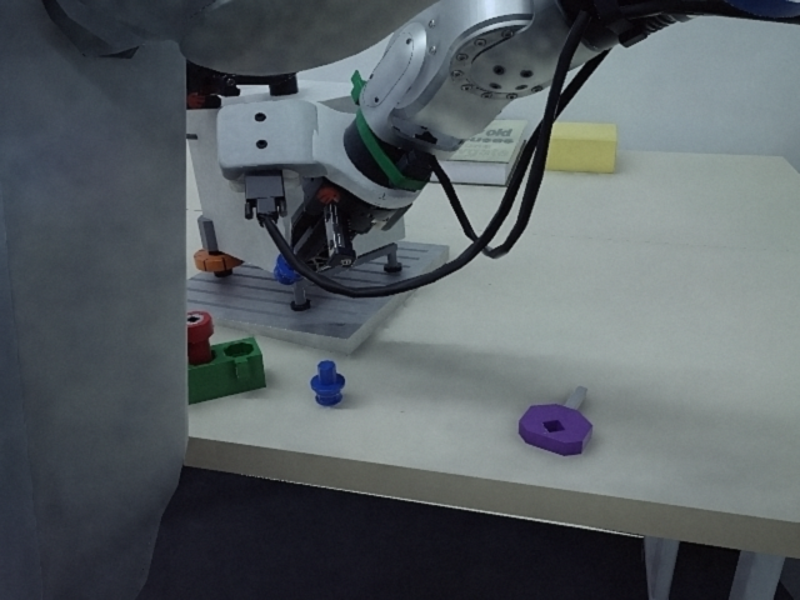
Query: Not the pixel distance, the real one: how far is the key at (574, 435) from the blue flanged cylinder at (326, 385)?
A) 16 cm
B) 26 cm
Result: A) 16 cm
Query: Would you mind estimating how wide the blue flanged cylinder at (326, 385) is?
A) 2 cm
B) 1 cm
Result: A) 2 cm
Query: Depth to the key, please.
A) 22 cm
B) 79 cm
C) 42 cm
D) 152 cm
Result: C) 42 cm
